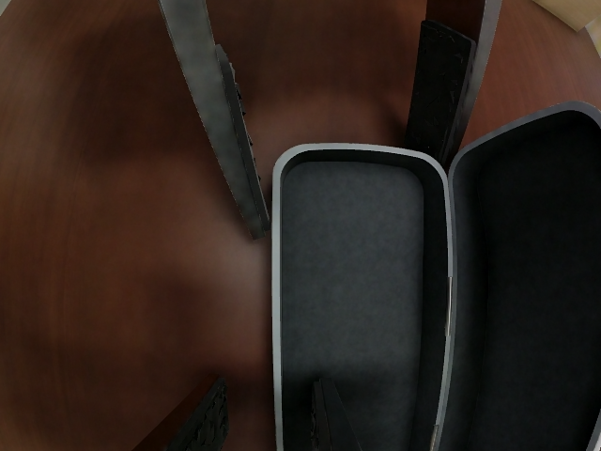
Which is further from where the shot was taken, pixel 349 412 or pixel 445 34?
pixel 349 412

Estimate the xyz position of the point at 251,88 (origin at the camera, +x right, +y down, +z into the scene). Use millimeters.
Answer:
(-20, -55, 107)

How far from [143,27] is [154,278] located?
12.1cm

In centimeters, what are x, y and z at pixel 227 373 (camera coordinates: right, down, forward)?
(-2.6, 5.4, 9.4)

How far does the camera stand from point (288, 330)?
0.308 ft

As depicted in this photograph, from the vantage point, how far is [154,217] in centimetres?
9.7

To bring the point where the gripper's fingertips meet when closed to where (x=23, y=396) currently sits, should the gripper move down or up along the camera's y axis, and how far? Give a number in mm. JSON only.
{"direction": "down", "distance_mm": 24}

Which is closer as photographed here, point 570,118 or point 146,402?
point 570,118

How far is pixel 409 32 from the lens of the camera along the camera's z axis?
121 mm

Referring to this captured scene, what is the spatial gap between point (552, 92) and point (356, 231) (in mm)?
187

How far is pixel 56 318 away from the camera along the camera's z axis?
87 millimetres

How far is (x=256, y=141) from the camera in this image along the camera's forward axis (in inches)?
4.13

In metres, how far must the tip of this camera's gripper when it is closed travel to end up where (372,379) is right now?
0.039

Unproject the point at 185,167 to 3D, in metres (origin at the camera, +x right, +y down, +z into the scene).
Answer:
(-0.043, -0.022, 0.101)

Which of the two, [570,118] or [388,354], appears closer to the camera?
[570,118]

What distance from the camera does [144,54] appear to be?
0.342 feet

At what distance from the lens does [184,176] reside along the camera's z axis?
100 mm

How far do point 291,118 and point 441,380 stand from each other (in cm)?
11.1

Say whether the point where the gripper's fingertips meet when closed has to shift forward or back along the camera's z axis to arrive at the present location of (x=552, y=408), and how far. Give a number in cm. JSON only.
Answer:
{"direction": "back", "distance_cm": 3.3}

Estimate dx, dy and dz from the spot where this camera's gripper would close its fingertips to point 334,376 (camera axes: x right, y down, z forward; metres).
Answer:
(0.023, -0.007, 0.010)

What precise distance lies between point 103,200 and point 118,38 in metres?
0.085

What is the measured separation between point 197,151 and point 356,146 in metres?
0.058

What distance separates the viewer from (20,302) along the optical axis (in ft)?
0.278

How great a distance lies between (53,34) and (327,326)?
0.709 ft

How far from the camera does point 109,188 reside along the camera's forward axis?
0.096m
